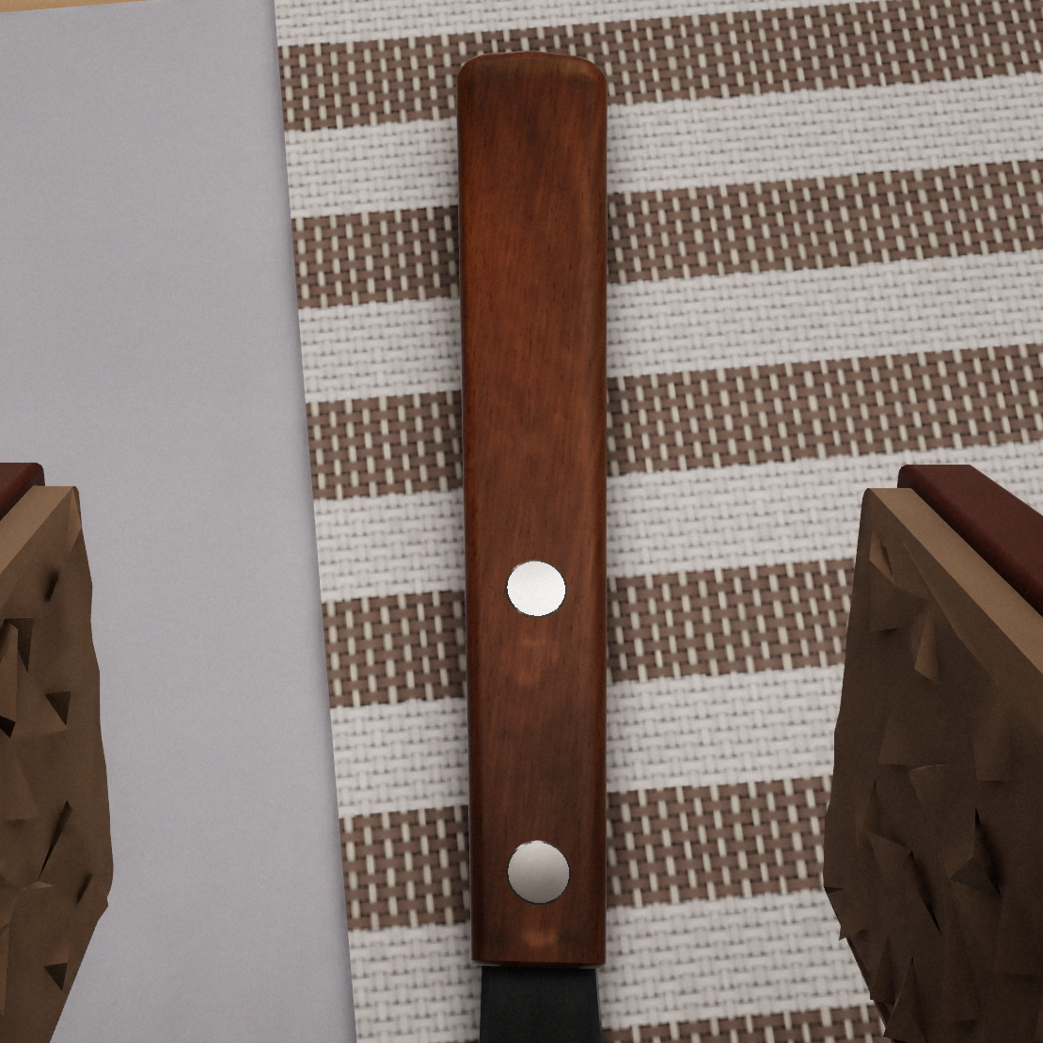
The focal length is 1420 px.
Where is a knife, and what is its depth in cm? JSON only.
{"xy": [537, 716], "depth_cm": 13.8}
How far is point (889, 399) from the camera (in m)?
0.160
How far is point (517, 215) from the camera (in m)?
0.152
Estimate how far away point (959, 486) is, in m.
0.065
